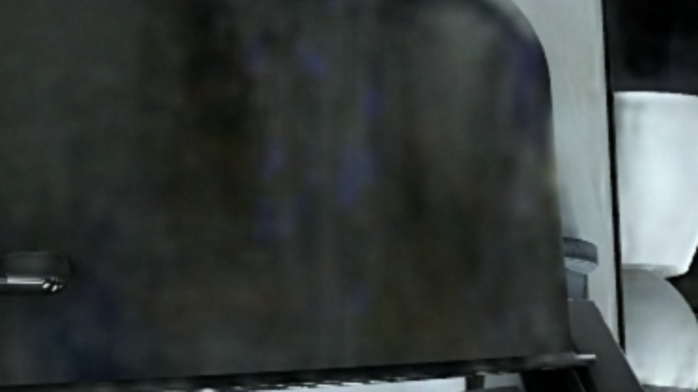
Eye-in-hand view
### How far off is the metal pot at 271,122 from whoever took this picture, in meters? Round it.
0.11 meters

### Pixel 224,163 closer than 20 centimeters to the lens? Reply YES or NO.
YES

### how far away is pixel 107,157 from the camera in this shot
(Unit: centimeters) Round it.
10 centimeters

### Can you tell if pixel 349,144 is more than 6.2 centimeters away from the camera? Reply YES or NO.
YES

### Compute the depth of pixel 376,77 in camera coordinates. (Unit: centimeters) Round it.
11 centimeters

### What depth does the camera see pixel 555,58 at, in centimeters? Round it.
73 centimeters

